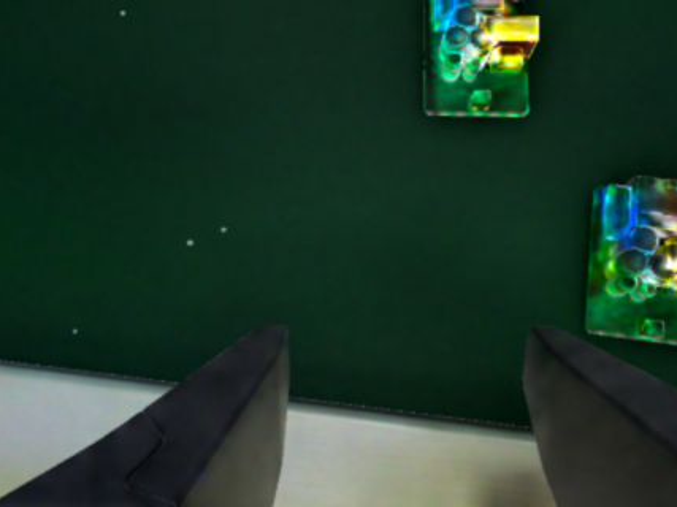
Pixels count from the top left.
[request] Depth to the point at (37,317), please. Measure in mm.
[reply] around 194 mm
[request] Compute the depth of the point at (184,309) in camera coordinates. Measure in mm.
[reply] around 194 mm
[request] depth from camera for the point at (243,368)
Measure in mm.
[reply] around 87 mm
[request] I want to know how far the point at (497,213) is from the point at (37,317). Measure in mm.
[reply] around 134 mm
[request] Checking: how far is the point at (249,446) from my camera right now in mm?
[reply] around 79 mm
